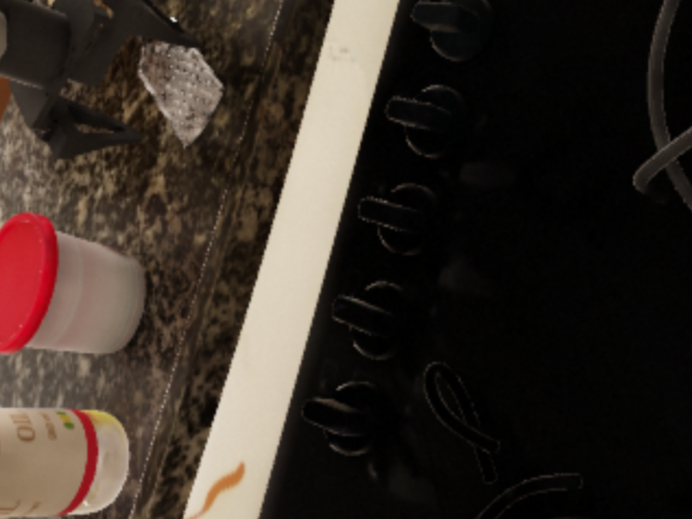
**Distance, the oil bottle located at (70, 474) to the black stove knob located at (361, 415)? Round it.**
approx 13 inches

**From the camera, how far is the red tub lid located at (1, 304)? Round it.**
That's 31 inches.

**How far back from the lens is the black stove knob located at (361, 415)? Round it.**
21 inches from the camera.

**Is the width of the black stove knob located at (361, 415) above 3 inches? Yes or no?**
No.

